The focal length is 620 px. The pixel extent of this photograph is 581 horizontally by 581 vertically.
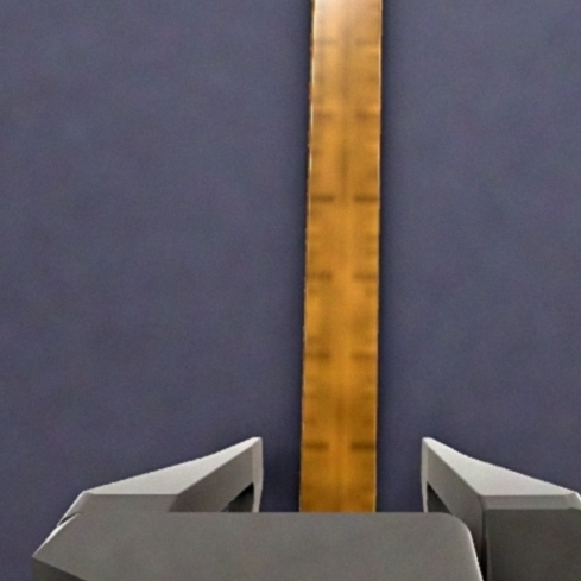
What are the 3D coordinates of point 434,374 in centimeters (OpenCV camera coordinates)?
(4.6, 2.6, 19.7)

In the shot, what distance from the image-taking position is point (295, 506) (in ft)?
0.666

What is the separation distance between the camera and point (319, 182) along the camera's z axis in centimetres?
19.5

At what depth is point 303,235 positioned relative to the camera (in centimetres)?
20.1

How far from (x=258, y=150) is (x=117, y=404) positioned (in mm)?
92

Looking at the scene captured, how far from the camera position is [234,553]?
107mm

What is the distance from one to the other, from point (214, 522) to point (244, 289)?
10.0 cm

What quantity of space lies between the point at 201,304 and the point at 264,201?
1.52 inches

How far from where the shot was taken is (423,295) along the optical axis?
0.645 ft

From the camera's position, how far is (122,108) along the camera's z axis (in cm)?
20.8

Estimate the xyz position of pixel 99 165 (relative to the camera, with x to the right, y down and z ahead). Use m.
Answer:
(-0.062, -0.042, 0.209)

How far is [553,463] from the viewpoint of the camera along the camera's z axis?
0.193 metres

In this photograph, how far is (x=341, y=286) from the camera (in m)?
0.195
